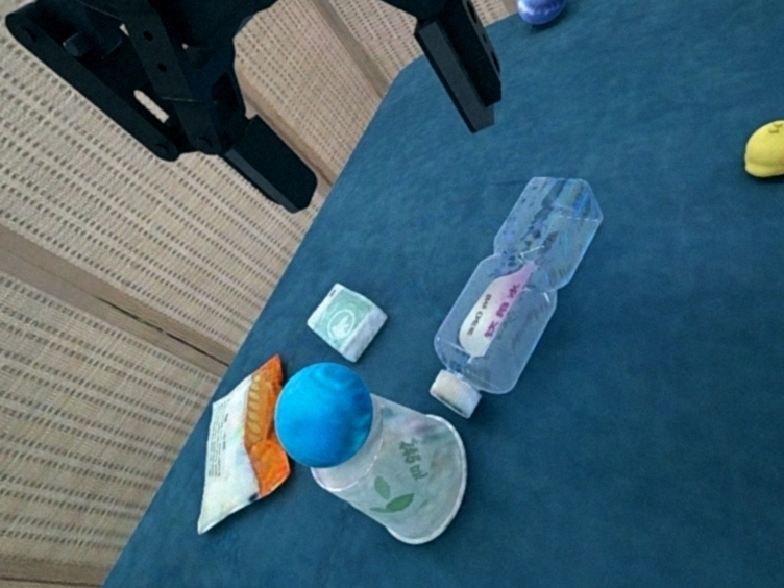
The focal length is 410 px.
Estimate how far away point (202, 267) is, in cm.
90.9
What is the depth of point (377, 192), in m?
0.54
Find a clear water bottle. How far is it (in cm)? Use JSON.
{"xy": [525, 280], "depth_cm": 25.9}
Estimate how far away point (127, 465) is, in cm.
88.5
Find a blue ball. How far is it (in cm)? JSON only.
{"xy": [341, 419], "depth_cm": 19.5}
